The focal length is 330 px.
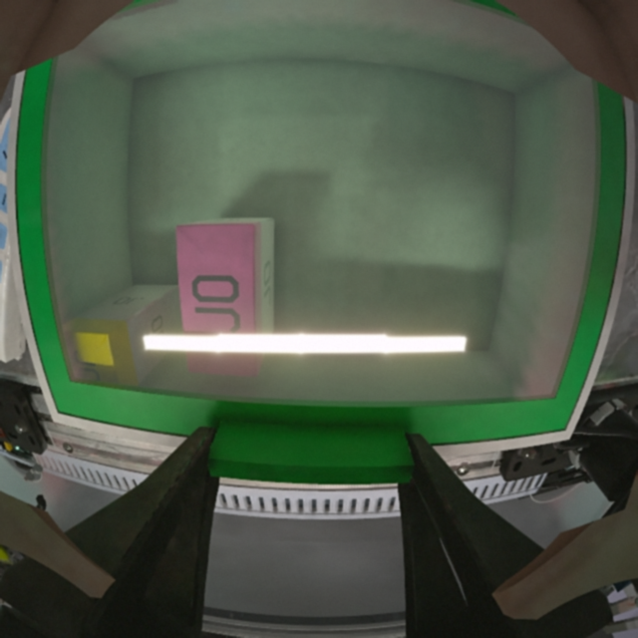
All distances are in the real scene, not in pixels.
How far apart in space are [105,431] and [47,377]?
0.108 ft

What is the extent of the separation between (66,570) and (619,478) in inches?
11.64

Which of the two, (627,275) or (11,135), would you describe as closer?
(11,135)

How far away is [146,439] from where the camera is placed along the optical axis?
0.106 metres

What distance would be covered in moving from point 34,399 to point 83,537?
0.923 feet

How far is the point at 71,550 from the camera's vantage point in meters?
0.009

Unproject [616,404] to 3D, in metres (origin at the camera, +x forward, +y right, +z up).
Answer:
(0.186, 0.245, -0.070)

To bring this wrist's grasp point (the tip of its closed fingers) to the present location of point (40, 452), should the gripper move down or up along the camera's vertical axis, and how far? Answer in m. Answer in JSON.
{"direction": "down", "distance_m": 0.086}

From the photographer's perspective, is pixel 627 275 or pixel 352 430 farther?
pixel 627 275

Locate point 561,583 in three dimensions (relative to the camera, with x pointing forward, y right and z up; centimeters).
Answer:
(0.9, 1.1, -1.2)

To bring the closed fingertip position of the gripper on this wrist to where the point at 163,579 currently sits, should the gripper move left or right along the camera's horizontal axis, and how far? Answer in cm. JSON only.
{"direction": "left", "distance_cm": 4.2}

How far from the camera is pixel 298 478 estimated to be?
0.087 meters

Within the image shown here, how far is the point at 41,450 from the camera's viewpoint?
0.706 ft

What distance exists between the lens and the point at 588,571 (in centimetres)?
0.8

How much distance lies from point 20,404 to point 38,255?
0.223 meters

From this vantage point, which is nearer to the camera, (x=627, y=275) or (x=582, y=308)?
(x=582, y=308)

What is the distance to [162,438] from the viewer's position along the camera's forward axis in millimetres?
105

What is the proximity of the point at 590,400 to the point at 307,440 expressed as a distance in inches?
9.82

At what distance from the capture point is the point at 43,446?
8.58 inches

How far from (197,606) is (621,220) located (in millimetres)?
185

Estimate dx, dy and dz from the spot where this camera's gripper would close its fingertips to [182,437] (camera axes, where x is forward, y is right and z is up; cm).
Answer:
(0.5, -4.5, 0.0)

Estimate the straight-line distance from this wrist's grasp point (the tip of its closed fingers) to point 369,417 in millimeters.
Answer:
21

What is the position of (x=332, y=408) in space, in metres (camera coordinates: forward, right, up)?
(0.100, 0.004, -0.028)

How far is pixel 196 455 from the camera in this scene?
80 millimetres

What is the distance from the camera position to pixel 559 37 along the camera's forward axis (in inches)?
0.32
